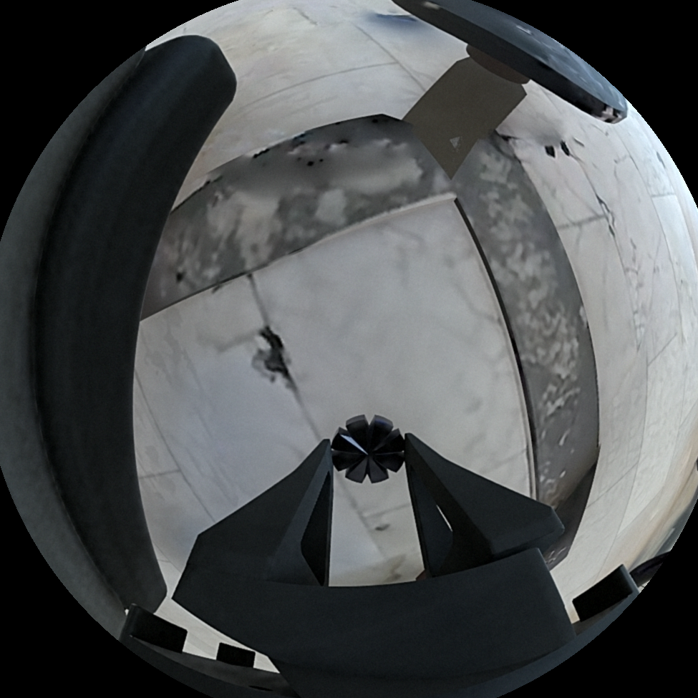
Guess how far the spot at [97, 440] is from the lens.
It's 8.2 cm away.
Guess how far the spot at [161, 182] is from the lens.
It's 8.1 cm away.
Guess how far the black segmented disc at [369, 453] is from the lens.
It's 10.6 cm away.
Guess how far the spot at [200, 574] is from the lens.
It's 2.9 cm away.
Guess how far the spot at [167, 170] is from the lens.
It's 8.0 cm away.
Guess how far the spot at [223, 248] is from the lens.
It's 13.8 cm away.
